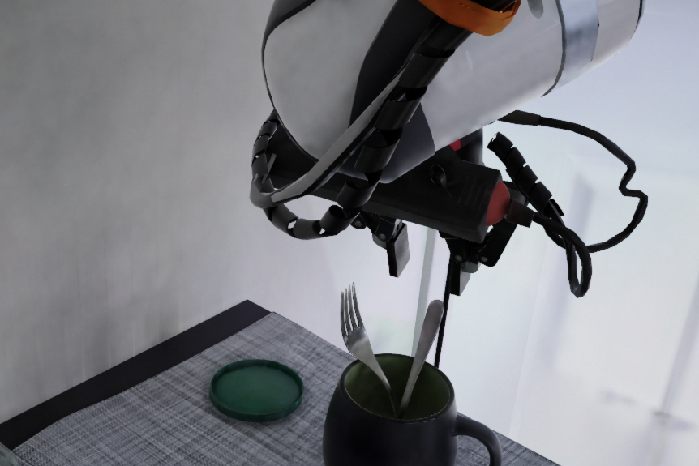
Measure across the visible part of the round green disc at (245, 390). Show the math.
True size ≈ 8.7 cm
Edge pixels: (209, 390), (304, 390)
Size in pixels = 304 − 209 = 95 px
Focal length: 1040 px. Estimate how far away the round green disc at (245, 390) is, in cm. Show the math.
Depth = focal length × true size ÷ size in pixels = 1040 × 8.7 ÷ 95 = 95.2 cm
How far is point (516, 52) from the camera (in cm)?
44.4
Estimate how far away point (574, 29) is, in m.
0.453
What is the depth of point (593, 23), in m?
0.457
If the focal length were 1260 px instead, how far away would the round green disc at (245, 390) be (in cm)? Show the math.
Depth = focal length × true size ÷ size in pixels = 1260 × 8.7 ÷ 95 = 115.4 cm
